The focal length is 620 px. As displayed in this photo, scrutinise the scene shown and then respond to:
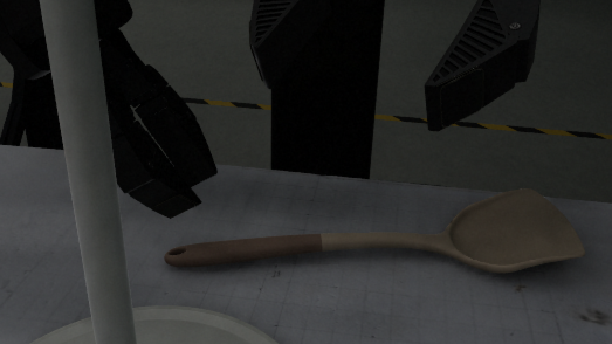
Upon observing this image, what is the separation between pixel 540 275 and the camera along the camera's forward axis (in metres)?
0.49

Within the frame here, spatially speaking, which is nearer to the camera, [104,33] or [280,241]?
[104,33]

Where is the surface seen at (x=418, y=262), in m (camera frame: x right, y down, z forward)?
(0.091, 0.073, 0.497)

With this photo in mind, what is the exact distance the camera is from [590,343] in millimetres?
423

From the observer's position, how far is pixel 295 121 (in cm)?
88.1

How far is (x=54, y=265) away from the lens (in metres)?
0.48

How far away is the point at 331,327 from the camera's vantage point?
0.43 metres

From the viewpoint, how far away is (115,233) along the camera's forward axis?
0.27 m

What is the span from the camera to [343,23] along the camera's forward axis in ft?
2.63

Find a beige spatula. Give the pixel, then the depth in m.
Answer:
[497, 243], 0.506 m

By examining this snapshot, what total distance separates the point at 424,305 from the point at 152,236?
0.749ft

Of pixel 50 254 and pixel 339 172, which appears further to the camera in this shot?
pixel 339 172

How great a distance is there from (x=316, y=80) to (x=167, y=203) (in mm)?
455

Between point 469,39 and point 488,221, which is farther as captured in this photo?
point 488,221

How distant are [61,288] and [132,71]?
16.7 centimetres

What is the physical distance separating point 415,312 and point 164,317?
17.6 cm

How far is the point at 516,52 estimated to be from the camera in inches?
10.22

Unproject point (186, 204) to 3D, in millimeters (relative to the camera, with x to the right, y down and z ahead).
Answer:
(-84, 22, 437)
